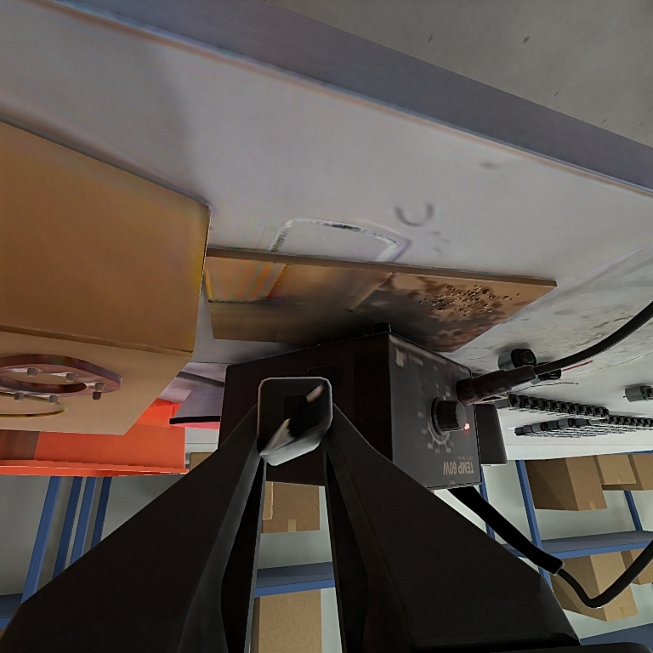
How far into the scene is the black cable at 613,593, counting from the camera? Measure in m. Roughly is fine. Approximately 0.23 meters.
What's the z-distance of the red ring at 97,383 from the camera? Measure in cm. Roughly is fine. Approximately 12 centimeters.
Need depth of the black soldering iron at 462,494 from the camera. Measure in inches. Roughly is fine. Approximately 12 inches.
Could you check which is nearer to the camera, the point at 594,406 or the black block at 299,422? The black block at 299,422.
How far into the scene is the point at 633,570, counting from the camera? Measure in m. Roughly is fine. Approximately 0.22 meters.
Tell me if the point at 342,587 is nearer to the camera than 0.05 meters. No.
